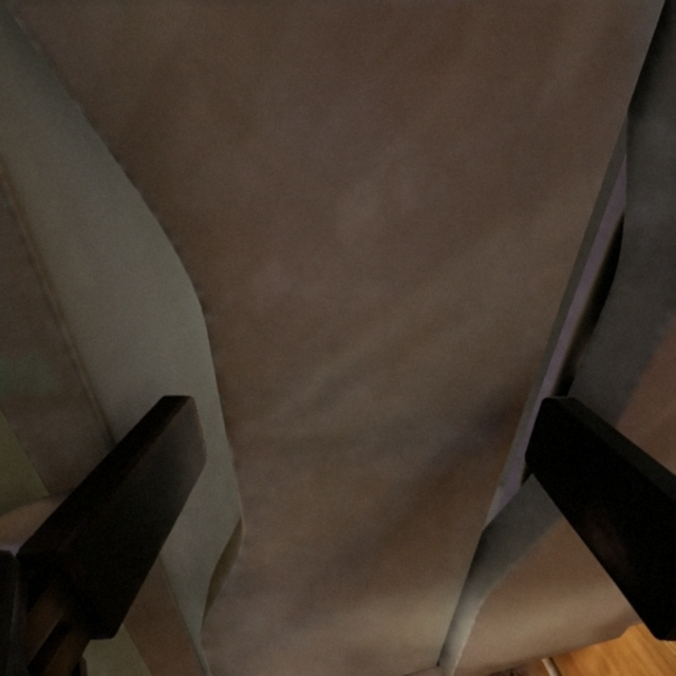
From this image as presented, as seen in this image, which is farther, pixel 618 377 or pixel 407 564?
pixel 407 564

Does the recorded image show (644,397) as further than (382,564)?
No

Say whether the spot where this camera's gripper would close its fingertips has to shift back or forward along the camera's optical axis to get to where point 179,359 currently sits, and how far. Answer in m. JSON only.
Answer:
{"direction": "forward", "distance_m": 0.017}

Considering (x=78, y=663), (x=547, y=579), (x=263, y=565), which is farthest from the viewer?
(x=547, y=579)

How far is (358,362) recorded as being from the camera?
0.066m

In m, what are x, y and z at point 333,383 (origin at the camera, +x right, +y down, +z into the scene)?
(-0.001, 0.010, 0.067)

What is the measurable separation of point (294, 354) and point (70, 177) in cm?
5.5

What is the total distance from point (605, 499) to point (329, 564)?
0.080 metres

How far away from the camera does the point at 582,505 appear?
61 mm

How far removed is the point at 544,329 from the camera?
2.81 inches

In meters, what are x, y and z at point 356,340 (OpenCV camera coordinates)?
(0.004, 0.001, 0.063)

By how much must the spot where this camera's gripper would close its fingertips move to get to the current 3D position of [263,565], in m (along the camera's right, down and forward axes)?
(-0.030, 0.052, 0.001)

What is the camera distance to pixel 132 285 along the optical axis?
78 millimetres

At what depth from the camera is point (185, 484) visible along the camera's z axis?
0.224ft

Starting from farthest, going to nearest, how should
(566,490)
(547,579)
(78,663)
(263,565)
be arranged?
1. (547,579)
2. (263,565)
3. (566,490)
4. (78,663)

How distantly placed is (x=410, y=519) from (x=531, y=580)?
63mm

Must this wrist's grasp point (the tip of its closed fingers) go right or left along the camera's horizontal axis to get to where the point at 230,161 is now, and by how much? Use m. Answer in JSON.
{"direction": "left", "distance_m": 0.024}

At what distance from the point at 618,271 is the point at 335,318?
77 mm

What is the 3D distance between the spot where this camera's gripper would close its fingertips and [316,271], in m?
0.046

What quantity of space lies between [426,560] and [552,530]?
4.4cm

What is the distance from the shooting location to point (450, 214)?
0.056 m

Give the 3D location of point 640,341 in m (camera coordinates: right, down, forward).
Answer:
(0.076, 0.001, 0.074)

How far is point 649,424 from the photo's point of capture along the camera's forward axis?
0.274 feet

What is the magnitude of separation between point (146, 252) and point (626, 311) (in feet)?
0.435

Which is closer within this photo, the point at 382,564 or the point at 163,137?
the point at 163,137

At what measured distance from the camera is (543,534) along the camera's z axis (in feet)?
0.328

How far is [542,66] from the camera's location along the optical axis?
4.8 centimetres
